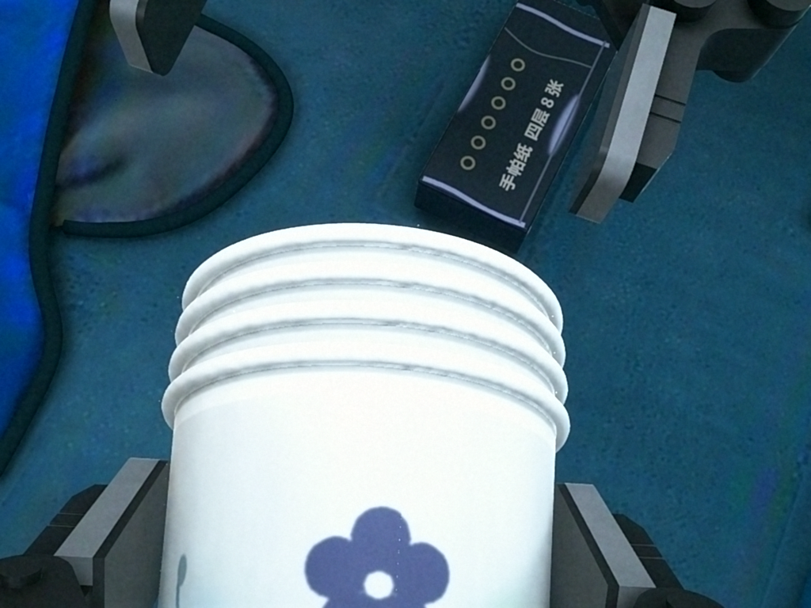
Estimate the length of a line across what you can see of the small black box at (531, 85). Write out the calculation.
True size ≈ 11.7 cm
Edges: (461, 229), (571, 7)
Size in the image = √((571 − 461)² + (229 − 7)²) = 248 px
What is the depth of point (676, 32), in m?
0.164
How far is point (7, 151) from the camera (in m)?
0.353
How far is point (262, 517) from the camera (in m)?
0.115
